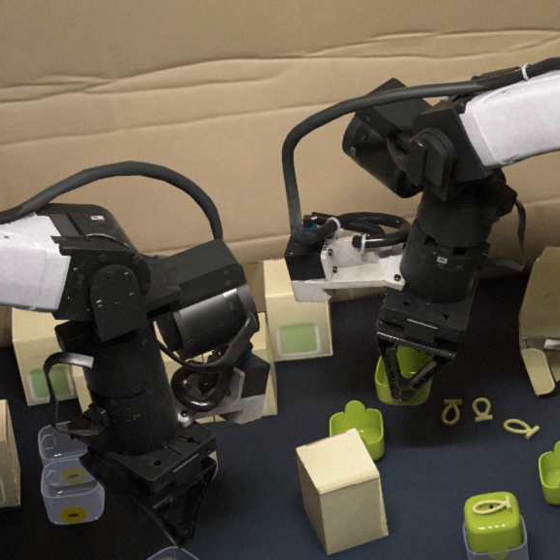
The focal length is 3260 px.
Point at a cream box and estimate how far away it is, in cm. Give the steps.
Position in the image: (342, 472)
Opposite edges: (324, 438), (359, 544)
Apparent size = sqrt((359 - 324)^2 + (544 - 438)^2) = 112 px
Physical size ≈ 8.6 cm
Depth = focal length * physical size / apparent size = 3260 * 8.6 / 112 = 250.3 cm
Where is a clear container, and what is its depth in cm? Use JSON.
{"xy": [68, 478], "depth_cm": 258.7}
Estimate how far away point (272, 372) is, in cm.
264.4
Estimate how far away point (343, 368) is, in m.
2.678
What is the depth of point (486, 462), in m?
2.557
